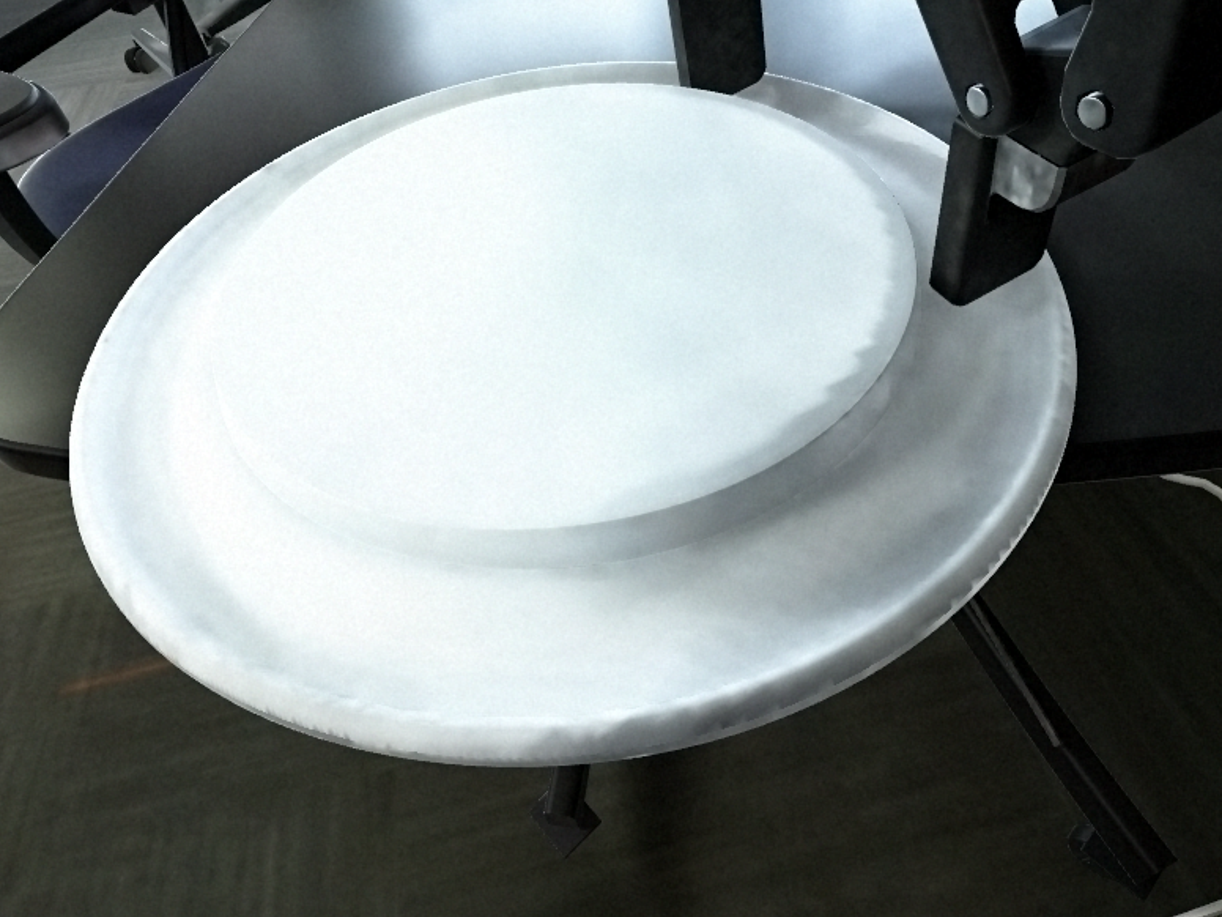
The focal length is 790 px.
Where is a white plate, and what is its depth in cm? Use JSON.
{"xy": [625, 437], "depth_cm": 12.3}
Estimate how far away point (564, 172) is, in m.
0.17
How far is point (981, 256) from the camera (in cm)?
13.8
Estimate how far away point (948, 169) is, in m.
0.13
